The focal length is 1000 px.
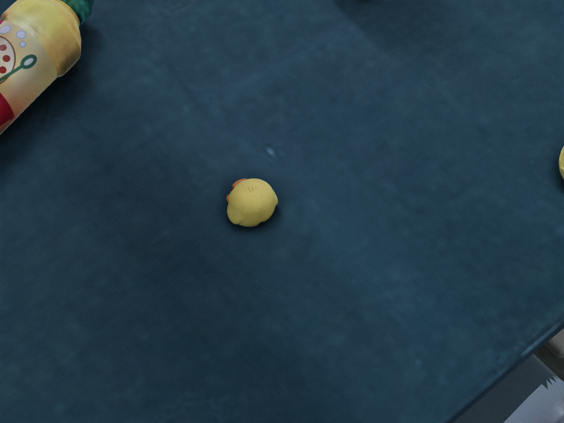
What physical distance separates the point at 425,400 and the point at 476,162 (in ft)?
0.610

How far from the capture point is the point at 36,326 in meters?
0.654

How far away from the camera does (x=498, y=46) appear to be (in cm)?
77.7

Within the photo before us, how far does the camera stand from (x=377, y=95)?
0.752m

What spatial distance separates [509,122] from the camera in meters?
0.741

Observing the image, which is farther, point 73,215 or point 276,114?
point 276,114

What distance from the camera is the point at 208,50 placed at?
0.771 meters

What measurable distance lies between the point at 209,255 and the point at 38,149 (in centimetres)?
15.4

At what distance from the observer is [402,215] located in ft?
2.296

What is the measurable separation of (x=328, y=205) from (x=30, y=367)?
22.9 centimetres

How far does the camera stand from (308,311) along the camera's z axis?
0.662 m

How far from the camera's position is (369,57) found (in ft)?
2.527

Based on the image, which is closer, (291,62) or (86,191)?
(86,191)

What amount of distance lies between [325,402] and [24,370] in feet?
0.633

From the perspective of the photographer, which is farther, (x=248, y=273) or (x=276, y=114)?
(x=276, y=114)

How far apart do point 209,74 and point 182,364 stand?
23.5 centimetres

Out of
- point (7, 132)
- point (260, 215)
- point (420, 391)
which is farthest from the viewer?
point (7, 132)

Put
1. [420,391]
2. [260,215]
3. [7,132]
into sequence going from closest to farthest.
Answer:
[420,391]
[260,215]
[7,132]

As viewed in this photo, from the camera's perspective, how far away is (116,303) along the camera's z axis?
26.10 inches

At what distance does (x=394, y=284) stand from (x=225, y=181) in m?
0.142

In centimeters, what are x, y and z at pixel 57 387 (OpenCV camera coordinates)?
(-14.2, 11.1, 63.3)

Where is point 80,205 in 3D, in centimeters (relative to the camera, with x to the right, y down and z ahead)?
(-14.1, -0.4, 70.1)

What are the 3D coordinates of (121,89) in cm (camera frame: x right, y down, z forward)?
(-12.1, -9.2, 75.2)
